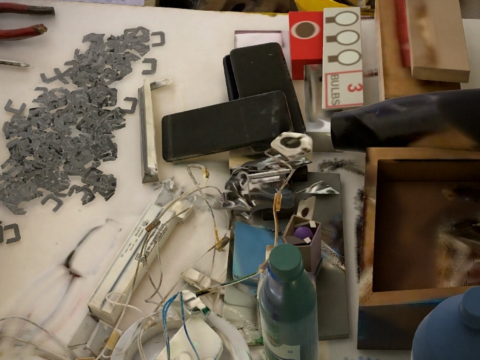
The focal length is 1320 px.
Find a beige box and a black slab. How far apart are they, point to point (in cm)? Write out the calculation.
Beige box: pixel (435, 50), depth ~ 155.2 cm
Black slab: pixel (262, 110), depth ~ 161.7 cm
Gap across the image ~ 21.3 cm
Depth gap = 161.7 - 155.2 = 6.5 cm
Distance = sqrt(gap across the image**2 + depth gap**2) = sqrt(21.3**2 + 6.5**2) = 22.3 cm
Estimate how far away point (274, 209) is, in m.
1.41
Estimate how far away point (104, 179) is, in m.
1.62
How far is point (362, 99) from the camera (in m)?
1.61
